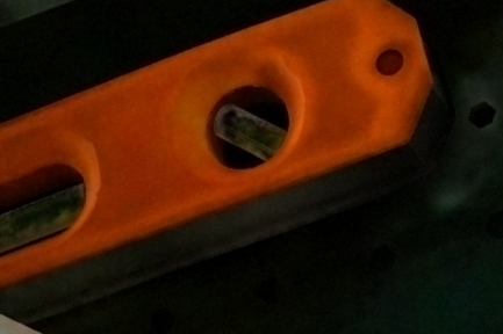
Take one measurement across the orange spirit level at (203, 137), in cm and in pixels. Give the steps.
True size: about 4.3 cm
Opposite edges: (174, 55), (243, 246)
Apparent size = sqrt((243 - 174)^2 + (246 - 55)^2) = 203 px
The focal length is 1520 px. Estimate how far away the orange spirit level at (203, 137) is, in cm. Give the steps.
Distance from the camera = focal length * true size / apparent size = 1520 * 4.3 / 203 = 32.2 cm
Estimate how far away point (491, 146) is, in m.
0.31
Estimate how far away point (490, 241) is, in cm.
29.7
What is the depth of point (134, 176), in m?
0.31
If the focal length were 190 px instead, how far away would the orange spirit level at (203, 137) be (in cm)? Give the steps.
Distance from the camera = focal length * true size / apparent size = 190 * 4.3 / 203 = 4.0 cm
